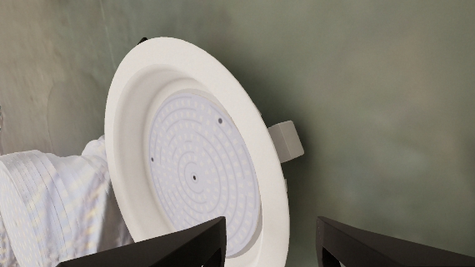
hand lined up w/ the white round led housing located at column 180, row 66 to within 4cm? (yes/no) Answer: No
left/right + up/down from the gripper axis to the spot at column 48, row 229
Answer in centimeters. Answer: 14.7cm to the left, 3.8cm down
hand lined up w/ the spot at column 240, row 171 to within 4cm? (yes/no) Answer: Yes
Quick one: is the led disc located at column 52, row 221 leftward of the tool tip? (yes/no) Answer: Yes
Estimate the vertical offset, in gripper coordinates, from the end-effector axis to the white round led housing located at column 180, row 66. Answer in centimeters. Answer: 6.7cm up
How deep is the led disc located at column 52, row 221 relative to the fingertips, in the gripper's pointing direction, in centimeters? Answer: Approximately 6.9cm
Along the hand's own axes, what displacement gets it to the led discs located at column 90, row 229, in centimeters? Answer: 13.1cm to the left, 4.9cm down, 8.4cm forward
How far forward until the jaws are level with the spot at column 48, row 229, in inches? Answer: Approximately 2.6in
